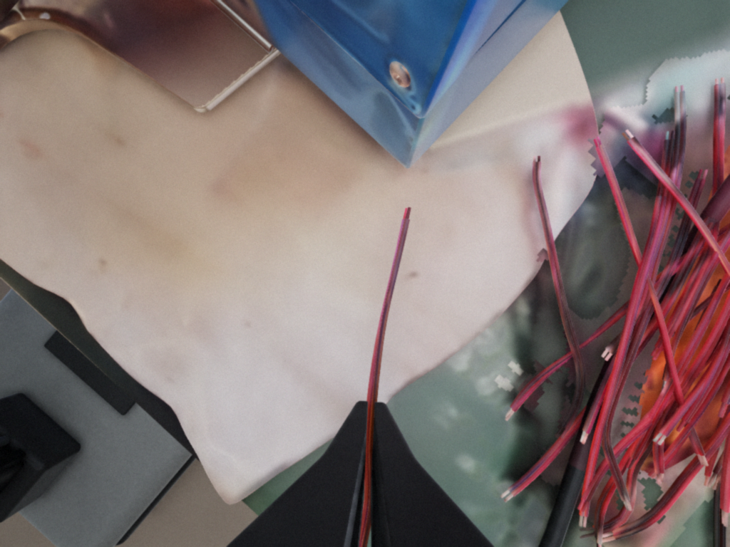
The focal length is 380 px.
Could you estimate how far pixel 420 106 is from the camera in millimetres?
92

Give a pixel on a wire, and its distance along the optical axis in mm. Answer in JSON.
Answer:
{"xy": [607, 439], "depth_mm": 142}

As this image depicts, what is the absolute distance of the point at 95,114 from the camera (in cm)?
15.6

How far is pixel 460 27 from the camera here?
67 mm

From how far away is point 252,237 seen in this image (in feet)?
0.50

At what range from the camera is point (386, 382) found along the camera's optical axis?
0.15 m

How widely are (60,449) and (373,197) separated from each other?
0.81 m

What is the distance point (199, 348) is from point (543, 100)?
17.2 cm

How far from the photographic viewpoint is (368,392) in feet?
0.36

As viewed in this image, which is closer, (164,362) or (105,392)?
(164,362)

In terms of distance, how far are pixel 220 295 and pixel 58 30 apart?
13.0cm

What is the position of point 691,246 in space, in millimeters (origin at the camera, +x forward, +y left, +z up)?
(141, -122, 10)

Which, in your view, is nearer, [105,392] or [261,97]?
[261,97]

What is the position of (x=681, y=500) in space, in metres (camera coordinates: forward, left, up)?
(0.148, -0.124, -0.089)

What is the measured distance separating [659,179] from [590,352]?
0.234 ft

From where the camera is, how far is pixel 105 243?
0.15 meters

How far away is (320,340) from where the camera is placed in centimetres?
15.2
